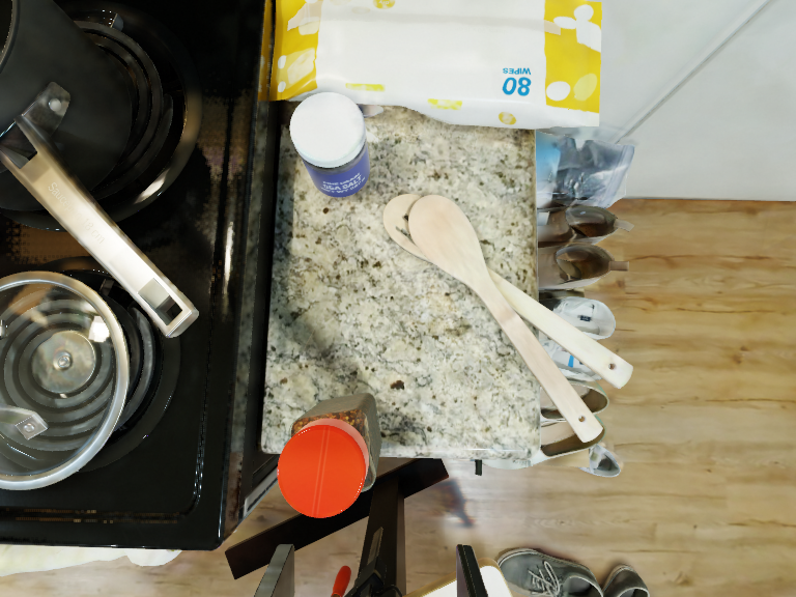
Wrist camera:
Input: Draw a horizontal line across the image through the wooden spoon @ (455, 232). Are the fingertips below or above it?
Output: Below.
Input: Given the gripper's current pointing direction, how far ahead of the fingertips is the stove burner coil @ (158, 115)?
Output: 19.2 cm.
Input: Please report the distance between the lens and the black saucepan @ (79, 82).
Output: 28.5 cm.
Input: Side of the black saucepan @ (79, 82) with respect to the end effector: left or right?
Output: Left.
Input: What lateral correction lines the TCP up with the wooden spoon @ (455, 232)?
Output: Right: 6.7 cm.
